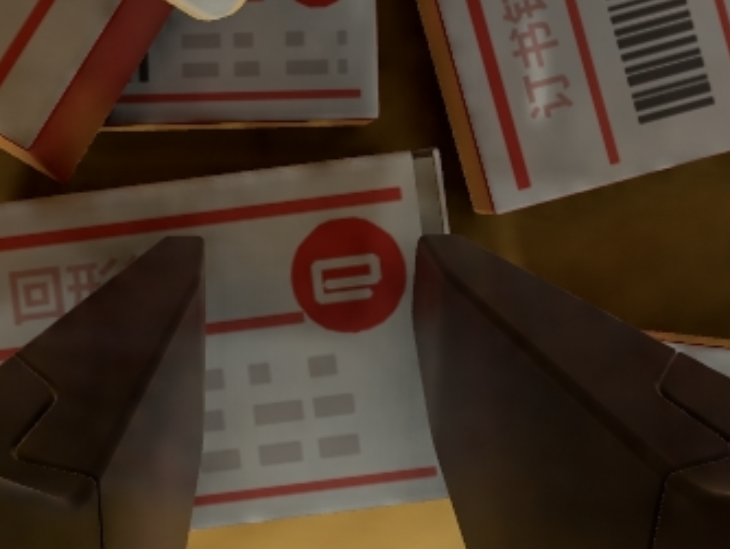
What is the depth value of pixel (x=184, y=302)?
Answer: 8.5 cm
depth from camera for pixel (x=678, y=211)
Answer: 14.8 cm
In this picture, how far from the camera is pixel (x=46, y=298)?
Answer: 11.0 cm
